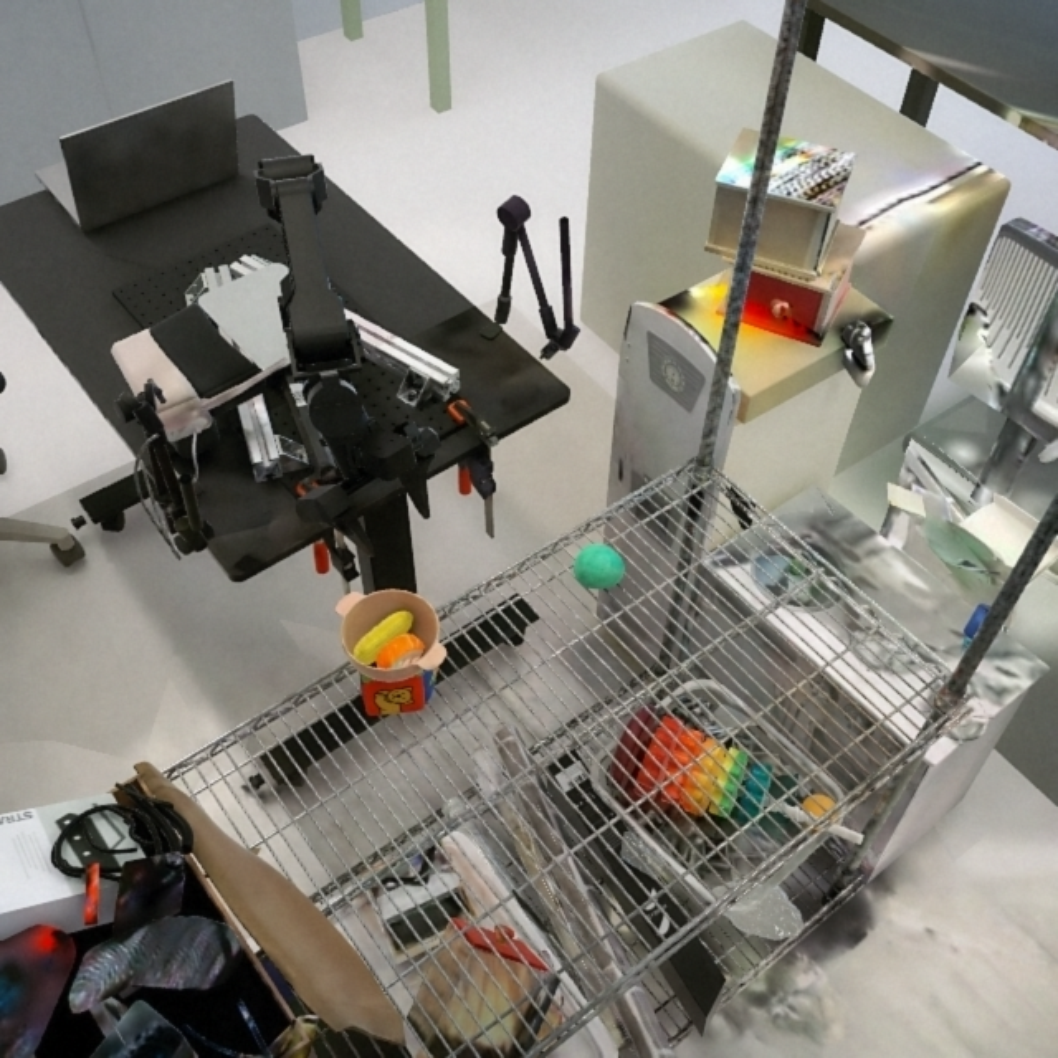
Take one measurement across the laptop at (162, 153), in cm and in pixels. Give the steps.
Physical size ≈ 36.7 cm
Edge pixels: (48, 192), (236, 128)
Apparent size = sqrt((236 - 48)^2 + (192 - 128)^2) = 199 px
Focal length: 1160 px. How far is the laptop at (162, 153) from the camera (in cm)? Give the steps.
Distance = focal length * physical size / apparent size = 1160 * 36.7 / 199 = 213.9 cm
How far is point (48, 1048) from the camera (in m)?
1.08
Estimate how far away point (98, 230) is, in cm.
205.9
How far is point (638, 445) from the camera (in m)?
2.00
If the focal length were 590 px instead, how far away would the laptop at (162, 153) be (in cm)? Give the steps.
Distance = focal length * physical size / apparent size = 590 * 36.7 / 199 = 108.8 cm
